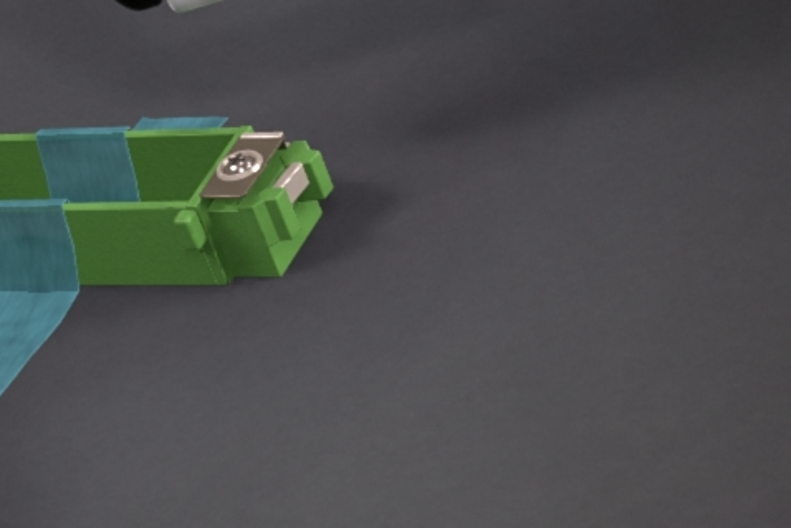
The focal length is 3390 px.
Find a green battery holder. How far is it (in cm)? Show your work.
Position in the image: (186, 216)
Opposite edges: (62, 211), (317, 202)
Span in the image = √((317 - 62)² + (211 - 202)²) = 255 px
Actual span ≈ 3.6 cm
Distance = focal length × actual span / span in the image = 3390 × 3.6 / 255 = 47.9 cm
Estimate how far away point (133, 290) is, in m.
0.49
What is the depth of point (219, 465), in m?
0.45
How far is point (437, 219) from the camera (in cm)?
47.6
